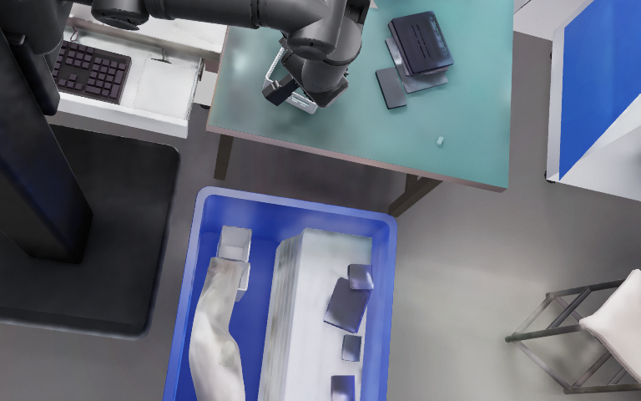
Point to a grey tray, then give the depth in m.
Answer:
[436,79], 1.646 m

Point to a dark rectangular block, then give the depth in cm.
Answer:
(339, 314), 158.0 cm

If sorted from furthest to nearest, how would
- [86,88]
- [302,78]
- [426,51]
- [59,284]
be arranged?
[59,284]
[426,51]
[86,88]
[302,78]

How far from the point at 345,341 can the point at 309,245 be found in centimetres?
25.6

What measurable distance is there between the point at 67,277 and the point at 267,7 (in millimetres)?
1208

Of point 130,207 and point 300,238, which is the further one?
point 130,207

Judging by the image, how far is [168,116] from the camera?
1517 millimetres

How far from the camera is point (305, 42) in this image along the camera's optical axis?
3.097 ft

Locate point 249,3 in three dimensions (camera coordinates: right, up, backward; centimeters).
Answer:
(-10.1, 28.2, -92.2)

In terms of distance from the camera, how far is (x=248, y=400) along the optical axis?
5.824 ft

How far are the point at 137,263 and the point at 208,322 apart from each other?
0.485 meters

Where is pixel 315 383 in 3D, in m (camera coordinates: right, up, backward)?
(-0.013, -0.439, -1.548)

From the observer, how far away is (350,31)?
3.402ft

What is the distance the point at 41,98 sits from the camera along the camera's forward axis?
114.2 cm

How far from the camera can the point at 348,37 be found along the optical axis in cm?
103.5

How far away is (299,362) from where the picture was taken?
155.4cm

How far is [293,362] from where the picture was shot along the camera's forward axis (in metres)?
1.551

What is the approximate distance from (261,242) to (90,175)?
0.548m

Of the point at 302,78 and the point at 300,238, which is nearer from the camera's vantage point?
the point at 302,78
